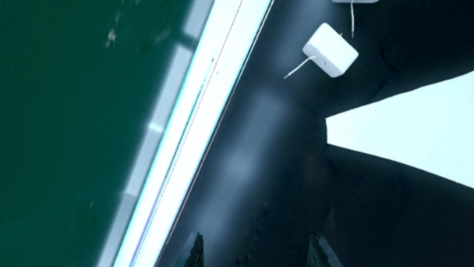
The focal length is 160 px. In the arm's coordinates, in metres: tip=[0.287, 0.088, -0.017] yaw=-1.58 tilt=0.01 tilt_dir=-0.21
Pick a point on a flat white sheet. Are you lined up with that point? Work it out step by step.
Flat white sheet: at (466, 147)
Going straight down, the gripper lands at: (252, 186)
Gap right in the picture ≈ 0.211 m
Gap up in the picture ≈ 0.041 m
Picture right, in the arm's axes = (cos(yaw), sin(yaw)) = (cos(-1.58), sin(-1.58)) = (-0.009, -1.000)
Picture up, in the arm's axes = (-sin(yaw), cos(yaw)) = (1.000, -0.009)
Move = gap right × picture right + gap up × picture up = 0.211 × (-0.009, -1.000) + 0.041 × (1.000, -0.009) = (0.039, -0.211) m
New position = tip + move = (0.287, 0.088) + (0.039, -0.211) = (0.326, -0.123) m
Length of the move = √(0.039² + (-0.211)²) = 0.215 m
Lined up (within 0.02 m)? 0.215 ≥ 0.02, so no
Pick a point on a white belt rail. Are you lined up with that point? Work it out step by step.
White belt rail: at (251, 8)
Going straight down, the gripper lands at: (252, 186)
Gap right in the picture ≈ -0.001 m
Gap up in the picture ≈ 0.162 m
Picture right, in the arm's axes = (cos(yaw), sin(yaw)) = (cos(-1.58), sin(-1.58)) = (-0.009, -1.000)
Picture up, in the arm's axes = (-sin(yaw), cos(yaw)) = (1.000, -0.009)
Move = gap right × picture right + gap up × picture up = -0.001 × (-0.009, -1.000) + 0.162 × (1.000, -0.009) = (0.162, 0.000) m
New position = tip + move = (0.287, 0.088) + (0.162, 0.000) = (0.449, 0.088) m
Length of the move = √(0.162² + 0.000²) = 0.162 m
Lined up (within 0.02 m)? 0.162 ≥ 0.02, so no
